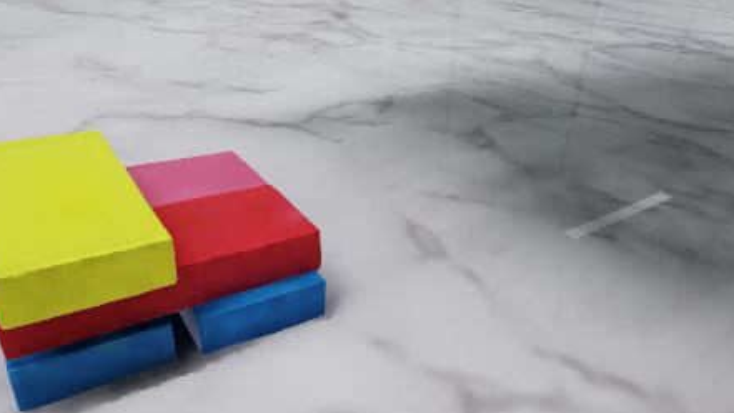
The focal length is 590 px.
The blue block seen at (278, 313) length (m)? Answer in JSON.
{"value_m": 0.020}

